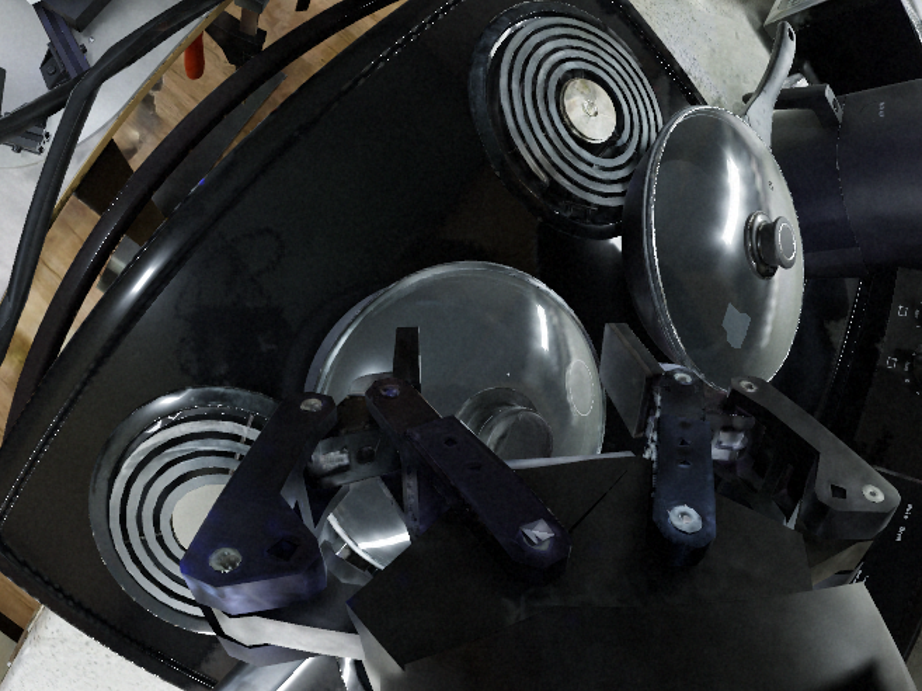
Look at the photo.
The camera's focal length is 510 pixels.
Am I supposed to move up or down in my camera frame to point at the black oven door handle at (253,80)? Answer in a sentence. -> It's up.
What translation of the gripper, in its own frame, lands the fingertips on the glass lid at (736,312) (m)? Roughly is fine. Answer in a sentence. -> It's 0.23 metres right, 0.07 metres down and 0.18 metres forward.
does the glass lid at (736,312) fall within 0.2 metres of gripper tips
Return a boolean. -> false
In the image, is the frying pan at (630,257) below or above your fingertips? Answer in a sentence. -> The frying pan at (630,257) appears above the fingertips in the image.
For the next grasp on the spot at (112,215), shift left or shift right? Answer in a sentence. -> Pretty sure it's left.
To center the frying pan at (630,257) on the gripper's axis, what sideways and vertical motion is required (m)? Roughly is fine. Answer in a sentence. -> To line the gripper up with the frying pan at (630,257) in its own frame, it should move 0.13 metres right and 0.03 metres down.
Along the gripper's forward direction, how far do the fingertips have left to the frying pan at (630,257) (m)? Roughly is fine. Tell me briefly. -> Roughly 0.21 metres ahead of the tips.
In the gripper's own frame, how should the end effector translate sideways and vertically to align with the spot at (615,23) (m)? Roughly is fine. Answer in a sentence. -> The sideways and vertical offset from the gripper's axis to the spot at (615,23) is 0.17 metres right and 0.18 metres up.
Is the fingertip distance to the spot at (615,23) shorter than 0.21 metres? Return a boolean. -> false
